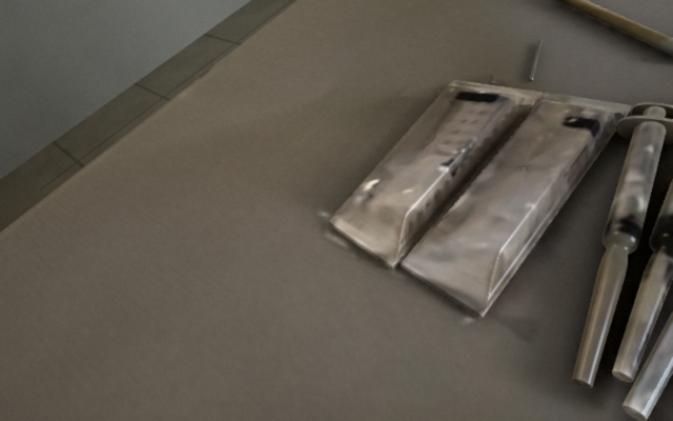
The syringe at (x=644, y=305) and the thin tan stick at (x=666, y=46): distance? 5.4in.
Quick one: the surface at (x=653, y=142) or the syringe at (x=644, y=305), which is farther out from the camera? The surface at (x=653, y=142).
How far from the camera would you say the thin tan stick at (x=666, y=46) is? 7.3in.
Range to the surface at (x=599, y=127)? 6.3in.
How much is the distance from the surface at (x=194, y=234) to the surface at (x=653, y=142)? 7.5in.
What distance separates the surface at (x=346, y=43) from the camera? 10.4in.
